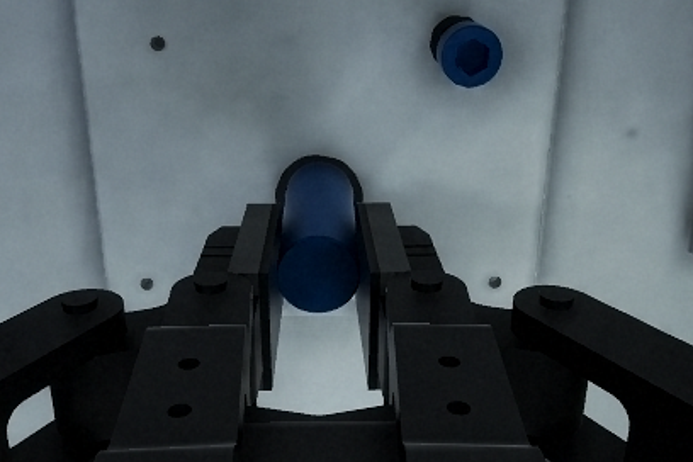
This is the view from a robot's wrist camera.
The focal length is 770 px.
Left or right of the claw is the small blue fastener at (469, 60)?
Right, that's it.
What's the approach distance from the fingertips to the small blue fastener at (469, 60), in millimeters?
Still 26 millimeters.
